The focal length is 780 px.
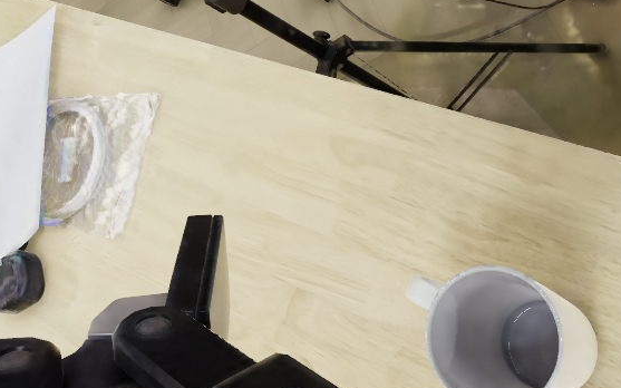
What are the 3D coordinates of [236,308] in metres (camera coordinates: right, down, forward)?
(-0.068, 0.103, 0.733)

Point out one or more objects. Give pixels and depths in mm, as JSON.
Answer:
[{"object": "plastic bag", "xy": [90, 151], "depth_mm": 851}, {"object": "white mug", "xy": [494, 330], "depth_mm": 579}]

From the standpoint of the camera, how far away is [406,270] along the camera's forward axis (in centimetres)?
65.3

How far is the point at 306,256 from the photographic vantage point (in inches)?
27.77

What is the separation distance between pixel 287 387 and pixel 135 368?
1.01 inches

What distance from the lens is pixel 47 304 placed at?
864 millimetres

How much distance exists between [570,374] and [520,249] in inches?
5.41

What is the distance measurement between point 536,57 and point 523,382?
878mm

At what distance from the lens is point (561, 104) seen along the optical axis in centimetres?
130.2

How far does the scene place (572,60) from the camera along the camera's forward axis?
1.304 meters

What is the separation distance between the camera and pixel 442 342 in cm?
51.2

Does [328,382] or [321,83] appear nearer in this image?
[328,382]

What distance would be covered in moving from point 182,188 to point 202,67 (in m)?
0.130

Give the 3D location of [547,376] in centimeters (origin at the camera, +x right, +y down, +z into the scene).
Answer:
(16.7, 12.6, 57.4)

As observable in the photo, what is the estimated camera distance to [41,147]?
2.924 ft

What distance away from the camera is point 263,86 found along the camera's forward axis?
0.767 metres
